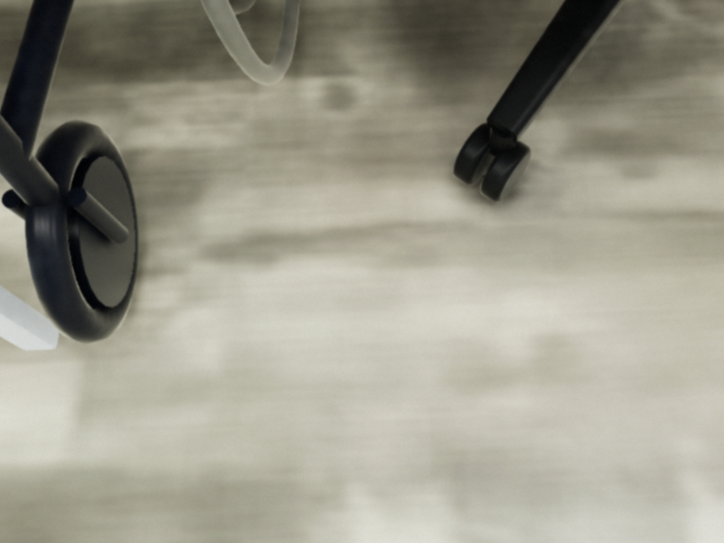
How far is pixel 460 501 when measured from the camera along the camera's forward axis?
599mm

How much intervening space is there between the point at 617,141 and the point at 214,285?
0.393m

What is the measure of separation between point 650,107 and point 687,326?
0.727 ft

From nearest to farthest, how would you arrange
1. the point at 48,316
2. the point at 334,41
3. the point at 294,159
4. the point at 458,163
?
the point at 48,316, the point at 458,163, the point at 294,159, the point at 334,41

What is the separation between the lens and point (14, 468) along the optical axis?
631 mm

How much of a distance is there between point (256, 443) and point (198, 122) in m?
0.314

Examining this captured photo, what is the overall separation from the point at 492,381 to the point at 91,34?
530 mm

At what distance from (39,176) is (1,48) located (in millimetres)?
364

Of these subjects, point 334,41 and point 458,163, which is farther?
point 334,41

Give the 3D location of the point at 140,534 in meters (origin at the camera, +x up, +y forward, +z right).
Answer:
(-0.202, 0.605, -0.170)

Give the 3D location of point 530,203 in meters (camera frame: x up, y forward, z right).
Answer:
(0.061, 0.697, 0.153)

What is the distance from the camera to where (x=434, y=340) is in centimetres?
65.2

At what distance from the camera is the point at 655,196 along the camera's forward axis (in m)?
0.693

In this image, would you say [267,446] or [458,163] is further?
[458,163]

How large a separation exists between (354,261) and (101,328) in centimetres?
21.5

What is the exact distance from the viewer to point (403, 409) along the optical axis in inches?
24.83

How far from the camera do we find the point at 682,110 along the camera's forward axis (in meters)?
0.727

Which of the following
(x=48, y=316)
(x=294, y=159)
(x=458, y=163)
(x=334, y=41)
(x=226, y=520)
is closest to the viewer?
(x=48, y=316)

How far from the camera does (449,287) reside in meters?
0.670

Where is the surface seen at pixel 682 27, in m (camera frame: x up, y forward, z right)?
(0.245, 0.764, 0.322)

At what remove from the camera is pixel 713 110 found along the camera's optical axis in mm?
725

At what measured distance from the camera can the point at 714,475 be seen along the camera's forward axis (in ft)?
1.952
